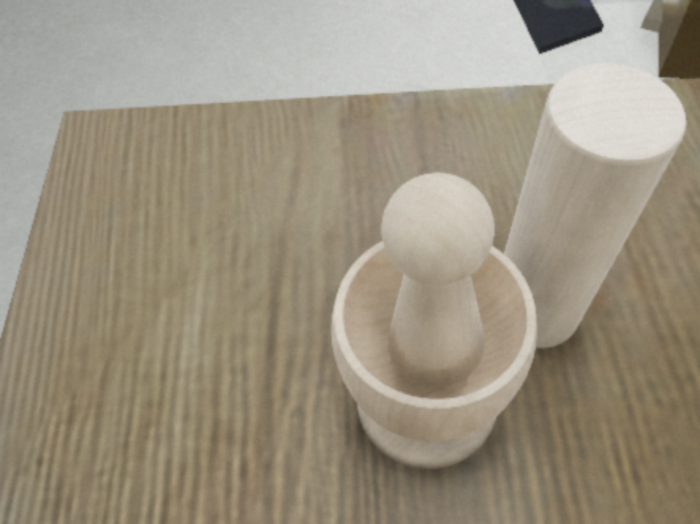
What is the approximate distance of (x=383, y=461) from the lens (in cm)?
18.4

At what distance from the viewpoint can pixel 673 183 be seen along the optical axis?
0.229m

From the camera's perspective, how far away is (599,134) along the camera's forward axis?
0.126m

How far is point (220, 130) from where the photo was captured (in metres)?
0.257

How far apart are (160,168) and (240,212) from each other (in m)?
0.039

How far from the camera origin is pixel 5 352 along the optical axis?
0.211m

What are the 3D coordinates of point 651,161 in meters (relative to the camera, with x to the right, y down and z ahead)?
(0.060, -0.020, 0.123)

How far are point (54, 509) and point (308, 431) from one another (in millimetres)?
71

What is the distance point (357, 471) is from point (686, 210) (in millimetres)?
147

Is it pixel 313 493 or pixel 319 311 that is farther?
pixel 319 311

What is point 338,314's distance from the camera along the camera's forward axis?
146 millimetres

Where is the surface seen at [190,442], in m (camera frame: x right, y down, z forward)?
(-0.045, 0.052, 0.191)

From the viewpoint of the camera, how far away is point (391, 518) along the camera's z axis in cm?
17.5

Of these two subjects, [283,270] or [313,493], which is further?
[283,270]

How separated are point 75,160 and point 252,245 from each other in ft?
0.265

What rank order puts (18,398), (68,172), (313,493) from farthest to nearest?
(68,172) → (18,398) → (313,493)

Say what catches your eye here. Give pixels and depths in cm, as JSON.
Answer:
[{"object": "wooden cup", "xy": [460, 430], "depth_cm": 14.3}, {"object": "pale wooden cylinder", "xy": [558, 243], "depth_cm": 15.1}]

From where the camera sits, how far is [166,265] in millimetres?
225
